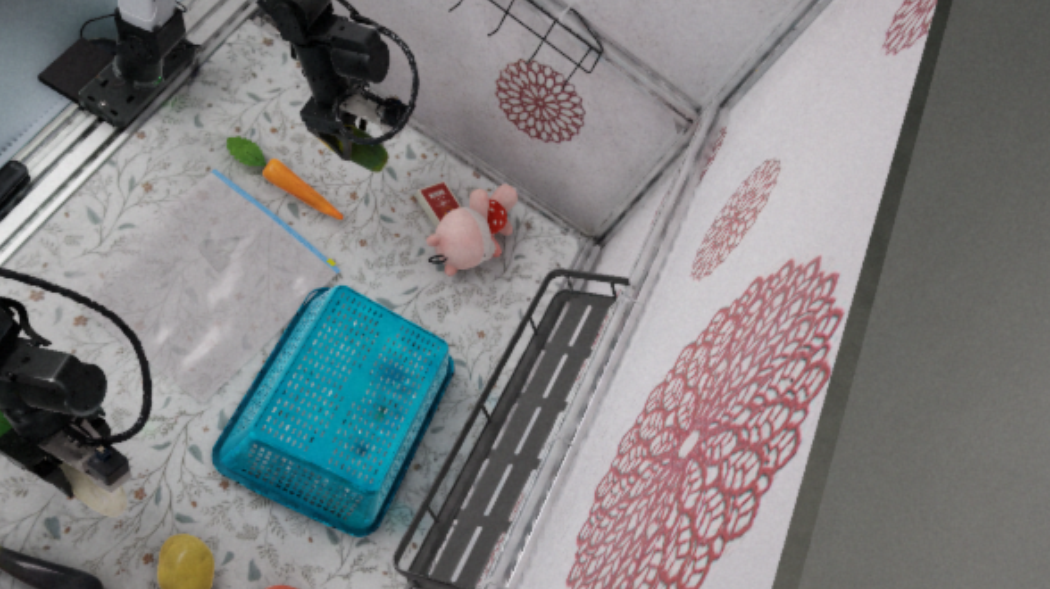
The true width of the blue plastic basket is 0.26 meters.
Of the yellow potato and the clear zip top bag at (238, 290), nearest the camera position is the yellow potato.
The pink plush toy appears at a camera distance of 1.54 meters.
